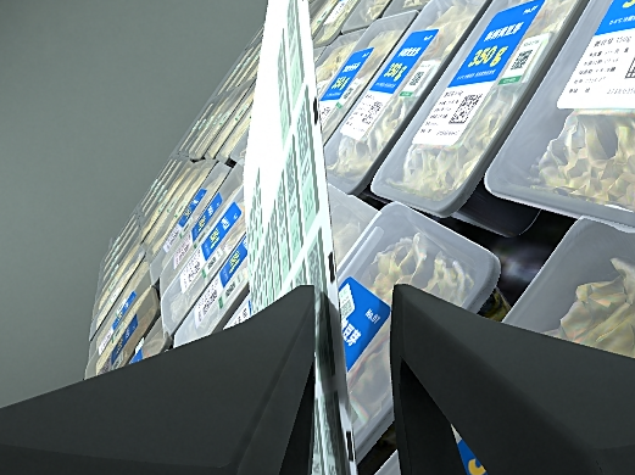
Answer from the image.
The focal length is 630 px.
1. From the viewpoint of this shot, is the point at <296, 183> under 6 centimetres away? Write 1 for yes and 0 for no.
0
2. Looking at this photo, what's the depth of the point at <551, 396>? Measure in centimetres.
4.2 centimetres
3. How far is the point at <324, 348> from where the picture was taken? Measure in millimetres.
104 millimetres
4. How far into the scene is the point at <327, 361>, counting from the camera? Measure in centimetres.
10.2 centimetres
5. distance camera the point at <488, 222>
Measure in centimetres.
29.5 centimetres
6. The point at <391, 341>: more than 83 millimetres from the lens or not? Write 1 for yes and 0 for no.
1
